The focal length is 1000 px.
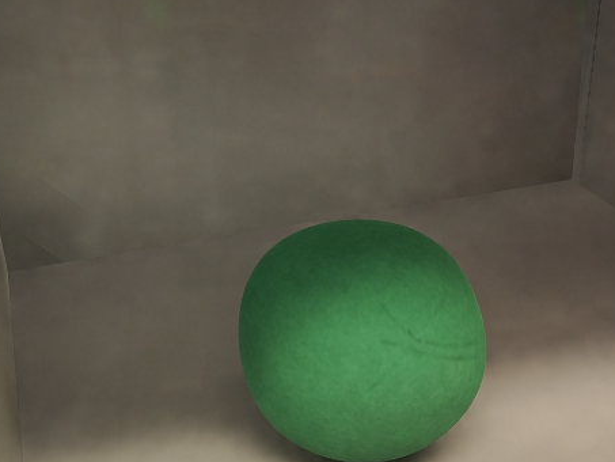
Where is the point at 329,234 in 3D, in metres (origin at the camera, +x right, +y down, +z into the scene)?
(0.005, 0.001, 0.243)

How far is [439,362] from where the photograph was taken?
23.2 centimetres

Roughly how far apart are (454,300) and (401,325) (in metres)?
0.017

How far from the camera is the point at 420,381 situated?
9.05 inches

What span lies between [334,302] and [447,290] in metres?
0.028

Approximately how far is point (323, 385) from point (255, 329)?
23 mm

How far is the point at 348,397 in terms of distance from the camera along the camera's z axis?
0.229 m

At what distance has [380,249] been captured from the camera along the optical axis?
237 millimetres

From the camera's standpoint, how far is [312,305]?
23.0cm

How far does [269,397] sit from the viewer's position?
9.56 inches

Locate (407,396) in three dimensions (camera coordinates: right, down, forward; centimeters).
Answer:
(2.3, 3.8, 23.0)

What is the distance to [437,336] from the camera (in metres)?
0.232

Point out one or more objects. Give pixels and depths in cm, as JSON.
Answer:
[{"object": "green ball", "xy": [318, 329], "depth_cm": 22.9}]

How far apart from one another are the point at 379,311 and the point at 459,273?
0.094 ft

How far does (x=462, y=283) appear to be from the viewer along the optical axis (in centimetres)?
24.4
